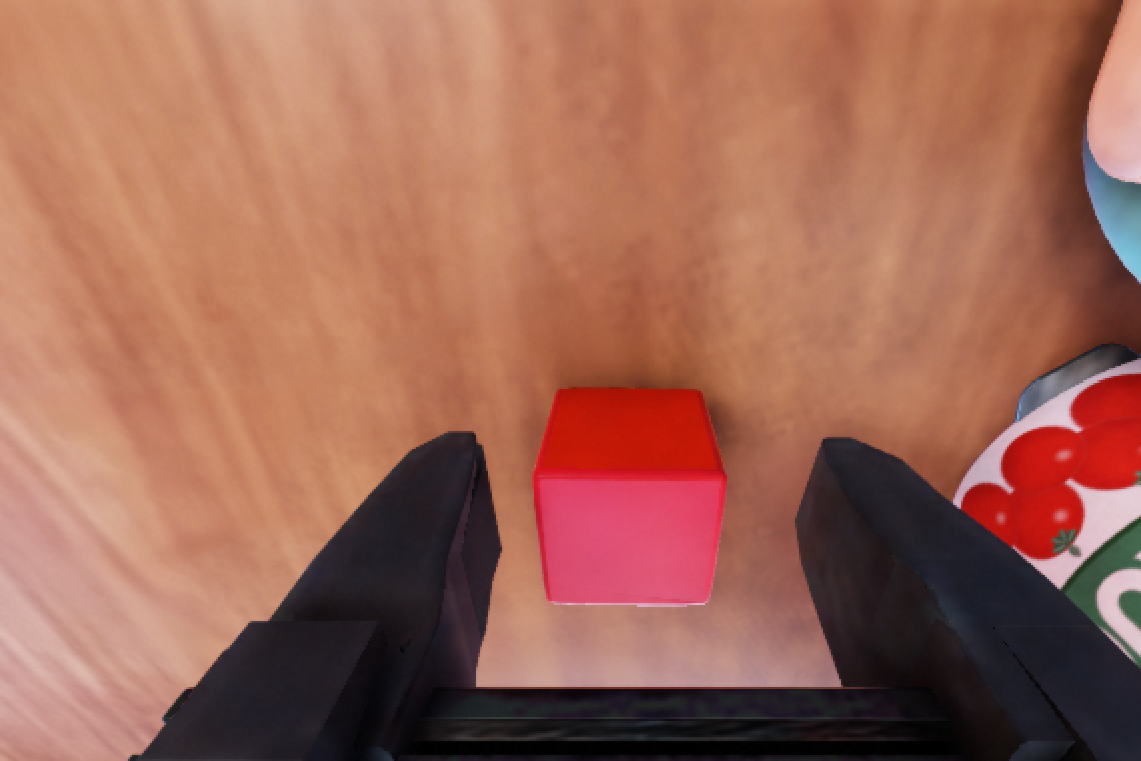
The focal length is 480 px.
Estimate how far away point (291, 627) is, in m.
0.05
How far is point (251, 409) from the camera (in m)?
0.10
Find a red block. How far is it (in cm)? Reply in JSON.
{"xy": [649, 517], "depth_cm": 7.5}
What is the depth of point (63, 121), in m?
0.07
